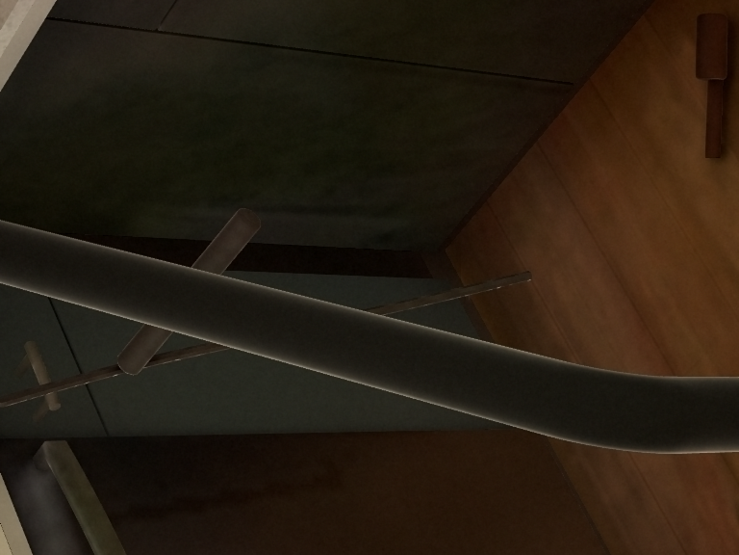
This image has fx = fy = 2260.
3D distance between the spot at (96, 411) and the spot at (43, 17) ... 0.4m
3D distance between the spot at (202, 87) and the spot at (171, 415) ... 0.3m
3D distance between the spot at (196, 226) and the spot at (648, 305) ... 0.6m
the spot at (43, 17) vs the spot at (648, 305) nearer ... the spot at (43, 17)
the spot at (267, 526) z-depth ... 2.3m
depth at the spot at (171, 415) ... 2.3m
the spot at (96, 411) depth value ... 2.3m
